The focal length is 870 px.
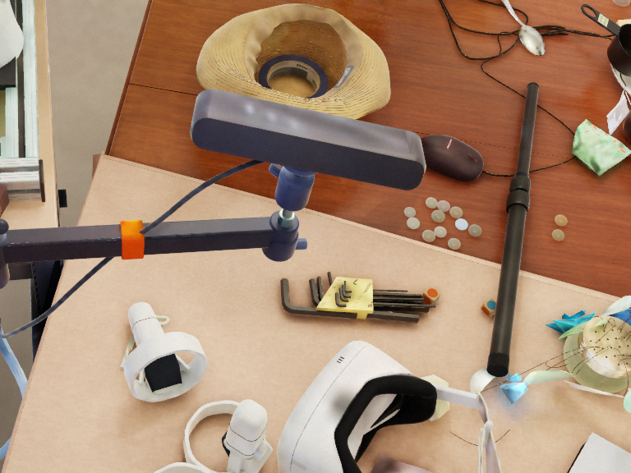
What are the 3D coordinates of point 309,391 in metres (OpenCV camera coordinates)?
(-0.007, 0.172, 0.970)

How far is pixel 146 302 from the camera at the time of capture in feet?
3.601

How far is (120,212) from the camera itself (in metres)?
1.172

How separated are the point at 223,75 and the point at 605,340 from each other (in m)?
0.612

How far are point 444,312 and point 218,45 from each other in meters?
0.495

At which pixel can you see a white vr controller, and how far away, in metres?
(247, 459), 0.947 metres

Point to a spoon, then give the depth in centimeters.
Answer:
[528, 39], 150.9 centimeters

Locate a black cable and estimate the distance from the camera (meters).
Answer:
(445, 11), 1.532 meters

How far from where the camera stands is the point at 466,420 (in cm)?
107.4

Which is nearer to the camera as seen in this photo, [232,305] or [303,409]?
[303,409]

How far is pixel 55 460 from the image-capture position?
0.963 m

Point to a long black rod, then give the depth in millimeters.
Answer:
(518,184), 1276 millimeters

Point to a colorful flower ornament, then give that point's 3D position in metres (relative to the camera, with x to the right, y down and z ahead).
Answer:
(601,354), at (0.359, 0.148, 1.095)

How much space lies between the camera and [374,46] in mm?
1310

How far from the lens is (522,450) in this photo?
1063mm

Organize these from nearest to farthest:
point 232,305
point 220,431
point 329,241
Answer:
point 220,431 → point 232,305 → point 329,241

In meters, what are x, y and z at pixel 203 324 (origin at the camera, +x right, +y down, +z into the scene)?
(-0.140, 0.110, 1.092)

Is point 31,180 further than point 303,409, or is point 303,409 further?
point 31,180

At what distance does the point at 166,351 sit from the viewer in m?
0.949

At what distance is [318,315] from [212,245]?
426mm

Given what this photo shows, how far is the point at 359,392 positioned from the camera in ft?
3.180

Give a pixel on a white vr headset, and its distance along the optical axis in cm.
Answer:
(386, 397), 98.6 cm

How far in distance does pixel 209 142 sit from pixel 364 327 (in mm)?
561
